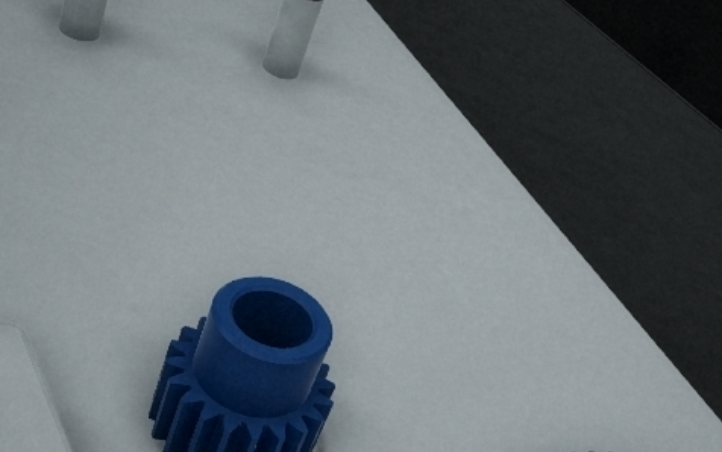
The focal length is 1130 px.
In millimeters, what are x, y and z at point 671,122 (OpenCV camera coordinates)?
(83, -28, 296)

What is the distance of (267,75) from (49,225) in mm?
70

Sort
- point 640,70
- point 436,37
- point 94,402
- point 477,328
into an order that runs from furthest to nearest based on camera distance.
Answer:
1. point 640,70
2. point 436,37
3. point 477,328
4. point 94,402

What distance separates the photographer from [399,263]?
0.634 ft

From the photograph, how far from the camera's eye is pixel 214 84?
219 millimetres

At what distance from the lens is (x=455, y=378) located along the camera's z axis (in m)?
0.17

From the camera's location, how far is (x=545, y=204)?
0.24 m

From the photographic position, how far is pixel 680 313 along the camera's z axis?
0.737 feet

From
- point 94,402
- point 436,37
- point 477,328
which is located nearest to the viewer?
point 94,402

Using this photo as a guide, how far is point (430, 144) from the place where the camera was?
0.23 meters

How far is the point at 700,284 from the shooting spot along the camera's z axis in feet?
0.77

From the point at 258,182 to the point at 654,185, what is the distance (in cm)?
11.0

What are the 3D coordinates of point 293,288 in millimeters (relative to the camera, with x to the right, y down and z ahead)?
(-9, 8, 145)

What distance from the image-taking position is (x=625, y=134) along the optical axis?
28.1 cm

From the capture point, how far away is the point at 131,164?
19.0 centimetres

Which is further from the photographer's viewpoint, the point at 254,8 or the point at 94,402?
the point at 254,8

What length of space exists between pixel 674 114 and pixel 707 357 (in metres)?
0.10

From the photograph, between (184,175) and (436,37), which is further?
(436,37)

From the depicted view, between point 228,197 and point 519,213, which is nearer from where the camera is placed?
point 228,197

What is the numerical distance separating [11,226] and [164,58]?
2.45 inches

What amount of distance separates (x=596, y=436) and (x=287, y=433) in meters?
0.06

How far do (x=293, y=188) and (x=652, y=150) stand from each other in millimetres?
117

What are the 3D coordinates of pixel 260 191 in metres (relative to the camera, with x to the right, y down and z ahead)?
(-0.017, -0.006, 0.196)
